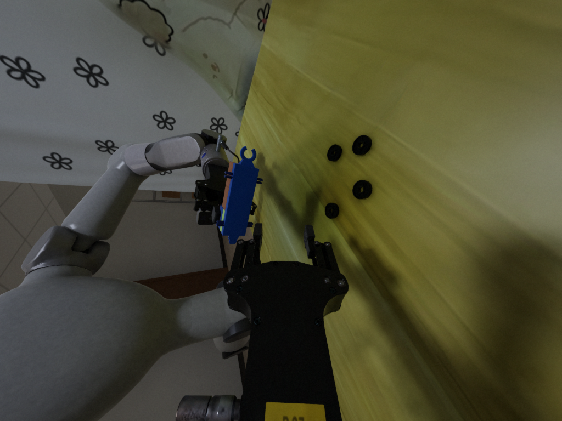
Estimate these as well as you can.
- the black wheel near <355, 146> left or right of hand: right
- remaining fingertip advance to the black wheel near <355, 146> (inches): 4.5
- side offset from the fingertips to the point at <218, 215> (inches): 3.4 to the left
